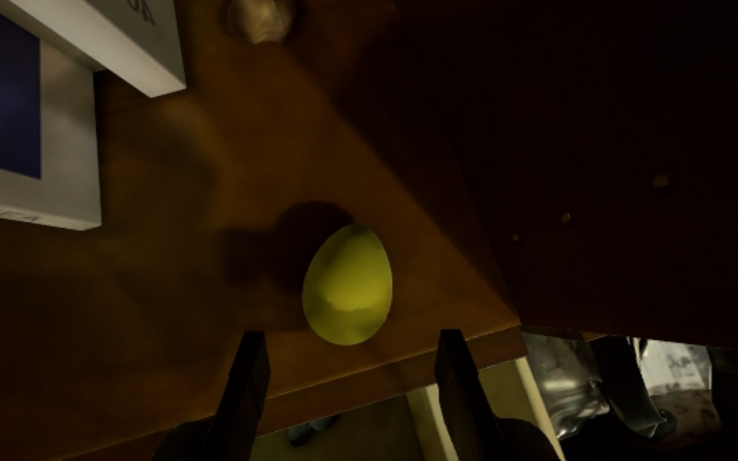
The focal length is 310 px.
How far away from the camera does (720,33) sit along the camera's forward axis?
60 mm

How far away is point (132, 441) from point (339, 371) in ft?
0.33

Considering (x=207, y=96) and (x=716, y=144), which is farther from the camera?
(x=207, y=96)

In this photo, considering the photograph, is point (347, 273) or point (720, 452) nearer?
point (347, 273)

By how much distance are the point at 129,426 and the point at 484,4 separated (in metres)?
0.22

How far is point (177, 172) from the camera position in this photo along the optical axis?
6.17 inches

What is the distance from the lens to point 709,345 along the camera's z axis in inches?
3.07

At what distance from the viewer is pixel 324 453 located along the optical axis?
16.61 inches

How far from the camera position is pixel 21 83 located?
12.5 cm

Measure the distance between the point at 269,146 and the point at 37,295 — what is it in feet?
0.43

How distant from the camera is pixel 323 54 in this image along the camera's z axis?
0.591 feet

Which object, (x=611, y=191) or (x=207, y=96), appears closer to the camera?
(x=611, y=191)

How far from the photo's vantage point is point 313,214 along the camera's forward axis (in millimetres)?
157

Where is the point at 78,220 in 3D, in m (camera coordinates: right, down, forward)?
(-0.137, -0.005, 0.135)

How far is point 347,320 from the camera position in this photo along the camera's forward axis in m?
0.11

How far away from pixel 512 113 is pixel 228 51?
16.2cm

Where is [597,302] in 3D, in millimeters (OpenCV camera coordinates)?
(71, 23, 106)
